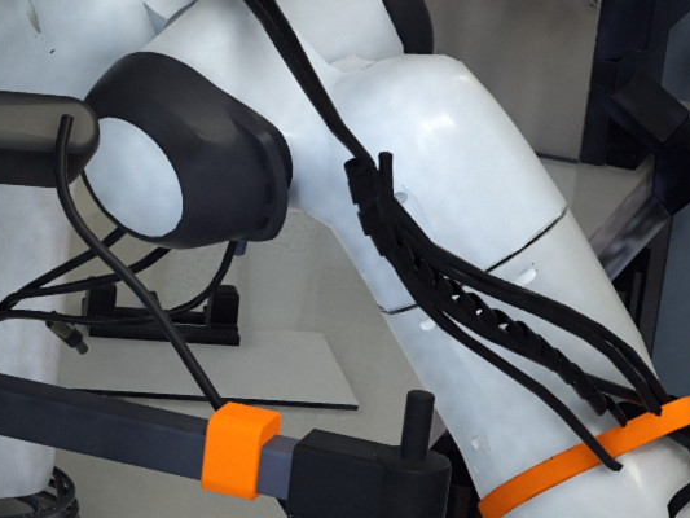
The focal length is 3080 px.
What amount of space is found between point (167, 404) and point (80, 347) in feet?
2.774

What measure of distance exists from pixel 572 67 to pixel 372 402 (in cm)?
103.1

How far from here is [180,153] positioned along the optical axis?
1.529 metres

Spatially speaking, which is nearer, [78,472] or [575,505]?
[575,505]

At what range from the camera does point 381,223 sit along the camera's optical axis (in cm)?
140.9

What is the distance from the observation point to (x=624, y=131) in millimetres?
3749

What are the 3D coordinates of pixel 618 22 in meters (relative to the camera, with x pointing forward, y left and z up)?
(3.595, -0.319, 0.276)

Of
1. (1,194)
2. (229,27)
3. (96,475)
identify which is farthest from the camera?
(96,475)

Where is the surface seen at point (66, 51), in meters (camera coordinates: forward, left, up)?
(1.631, 0.147, 0.110)

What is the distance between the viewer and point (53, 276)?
68.59 inches

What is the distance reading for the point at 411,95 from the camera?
5.005 feet

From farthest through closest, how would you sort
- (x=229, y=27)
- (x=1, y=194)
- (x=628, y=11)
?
(x=628, y=11)
(x=1, y=194)
(x=229, y=27)

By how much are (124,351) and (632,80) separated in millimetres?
1184

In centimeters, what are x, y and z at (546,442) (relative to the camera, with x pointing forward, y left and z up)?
(153.3, -10.1, -9.1)

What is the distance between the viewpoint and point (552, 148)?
3.651 meters

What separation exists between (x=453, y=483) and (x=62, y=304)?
76.7 cm

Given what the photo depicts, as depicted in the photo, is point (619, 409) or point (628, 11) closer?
point (619, 409)

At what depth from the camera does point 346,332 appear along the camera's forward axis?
2876mm

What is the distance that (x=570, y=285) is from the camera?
1540 mm

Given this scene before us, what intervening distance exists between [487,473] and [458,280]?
0.157m

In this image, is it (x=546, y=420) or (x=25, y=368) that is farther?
(x=25, y=368)

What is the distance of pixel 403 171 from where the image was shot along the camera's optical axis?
152.2cm

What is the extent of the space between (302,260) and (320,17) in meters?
1.508
